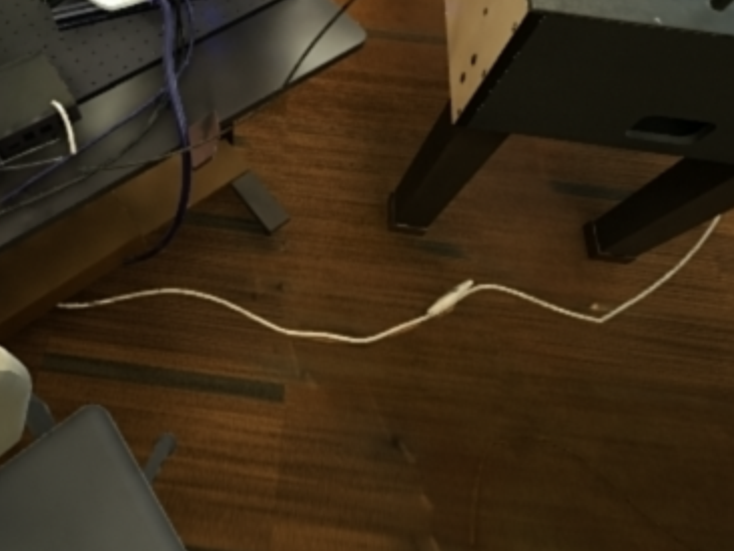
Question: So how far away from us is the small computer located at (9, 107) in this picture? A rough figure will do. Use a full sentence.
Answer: From the viewpoint of this photo, the small computer located at (9, 107) is 0.5 m away.

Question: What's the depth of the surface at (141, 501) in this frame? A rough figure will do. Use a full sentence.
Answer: The surface at (141, 501) lies at roughly 0.8 m from the camera.

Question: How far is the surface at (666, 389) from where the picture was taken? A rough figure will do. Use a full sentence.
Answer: By my estimate, the surface at (666, 389) is 1.6 m from the camera.

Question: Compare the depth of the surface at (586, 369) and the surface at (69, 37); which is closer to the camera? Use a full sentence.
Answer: From the camera's viewpoint, the closer of the surface at (586, 369) and the surface at (69, 37) is the surface at (69, 37).

